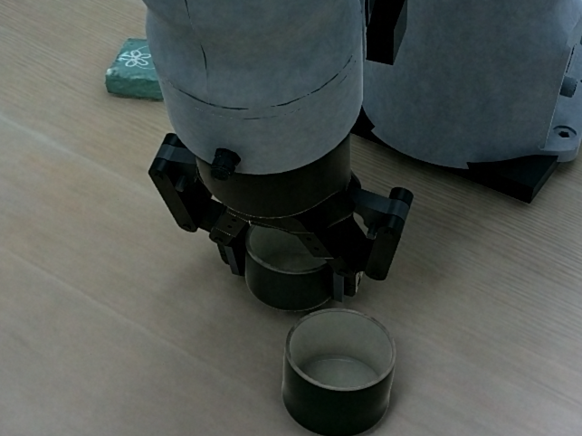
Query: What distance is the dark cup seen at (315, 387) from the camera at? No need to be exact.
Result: 19 inches
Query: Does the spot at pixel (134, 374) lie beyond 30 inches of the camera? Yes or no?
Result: no
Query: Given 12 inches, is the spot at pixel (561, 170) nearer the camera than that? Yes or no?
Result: no
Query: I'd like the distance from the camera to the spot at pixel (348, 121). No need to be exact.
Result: 17 inches
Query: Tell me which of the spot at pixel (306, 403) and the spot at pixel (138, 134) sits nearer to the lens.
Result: the spot at pixel (306, 403)
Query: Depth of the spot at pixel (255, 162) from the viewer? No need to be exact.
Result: 16 inches
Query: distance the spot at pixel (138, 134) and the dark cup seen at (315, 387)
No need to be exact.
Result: 11 inches
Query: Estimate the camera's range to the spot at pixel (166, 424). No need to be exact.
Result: 20 inches
